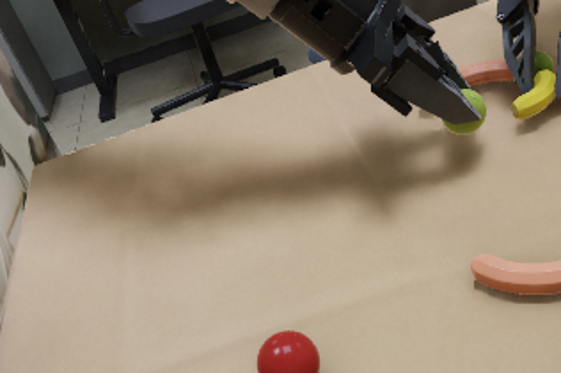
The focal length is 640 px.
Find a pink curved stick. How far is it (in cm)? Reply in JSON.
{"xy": [545, 272], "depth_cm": 34.9}
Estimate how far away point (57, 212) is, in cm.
60.6
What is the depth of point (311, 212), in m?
0.491
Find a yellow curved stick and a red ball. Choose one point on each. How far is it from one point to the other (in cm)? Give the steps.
Yellow curved stick: pixel (540, 95), depth ~ 49.4 cm
Red ball: pixel (281, 363), depth ~ 32.6 cm
Difference across the image ~ 26.1 cm
Depth difference = 49.4 - 32.6 = 16.8 cm
Straight-line distance = sqrt(difference across the image**2 + depth difference**2) = sqrt(26.1**2 + 16.8**2) = 31.0 cm
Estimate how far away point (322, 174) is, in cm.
53.3
